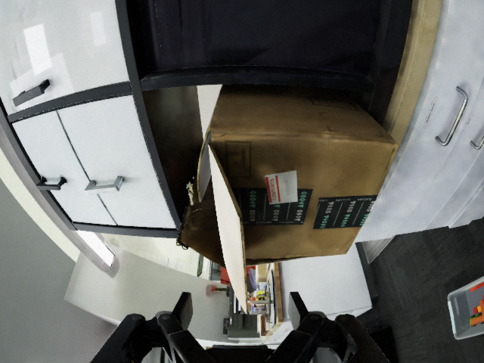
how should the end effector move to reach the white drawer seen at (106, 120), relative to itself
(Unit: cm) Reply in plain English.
21.9 cm left, 19.7 cm up and 13.6 cm forward in the hand's frame.
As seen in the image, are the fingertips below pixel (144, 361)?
No.
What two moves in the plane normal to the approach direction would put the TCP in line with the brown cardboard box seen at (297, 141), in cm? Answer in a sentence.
The move is 6.0 cm right and 14.0 cm up.
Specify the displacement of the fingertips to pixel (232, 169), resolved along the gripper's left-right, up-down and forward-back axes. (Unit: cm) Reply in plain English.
1.0 cm left, 11.2 cm up and 8.0 cm forward, relative to the hand.
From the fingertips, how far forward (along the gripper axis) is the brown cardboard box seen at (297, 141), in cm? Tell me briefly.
Close to 5.8 cm.
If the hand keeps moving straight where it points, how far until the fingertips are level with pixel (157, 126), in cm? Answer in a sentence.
I'd say 17.4 cm.
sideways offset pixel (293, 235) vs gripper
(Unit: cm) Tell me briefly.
Best guess: 8.0 cm right.
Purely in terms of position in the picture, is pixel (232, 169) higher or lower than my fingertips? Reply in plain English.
Pixel (232, 169) is higher in the picture.
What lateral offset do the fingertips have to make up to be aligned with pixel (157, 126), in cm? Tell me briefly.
Looks like 13.9 cm left.
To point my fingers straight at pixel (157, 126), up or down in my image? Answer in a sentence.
The gripper should go up.
